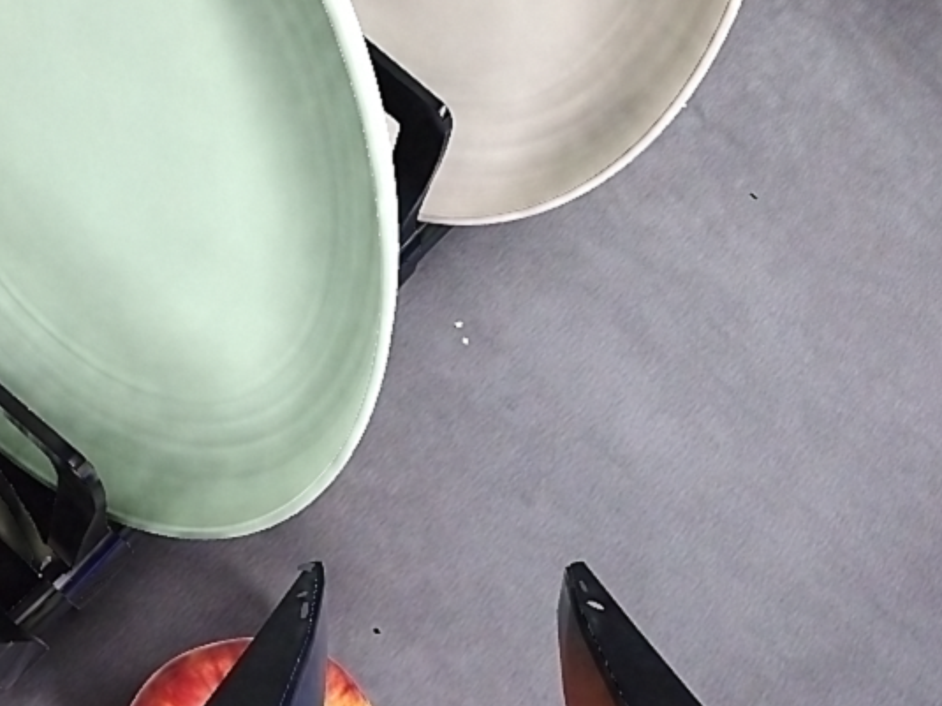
Distance from the end of the fingers to the surface at (166,476), please. Give it in meters. Reply in plain English.
From the end effector fingertips to the surface at (166,476) it is 0.148 m.
For alignment with the surface at (664,99), what lateral step should the arm take? Give it in meters. Reply in plain English.
With respect to the gripper tips, the lateral displacement of the surface at (664,99) is 0.062 m to the right.
From the tips of the fingers, how far forward along the approach axis is the surface at (664,99)? Give it in meters. Reply in plain English.
The gripper's remaining advance to be level with the surface at (664,99) is 0.158 m.
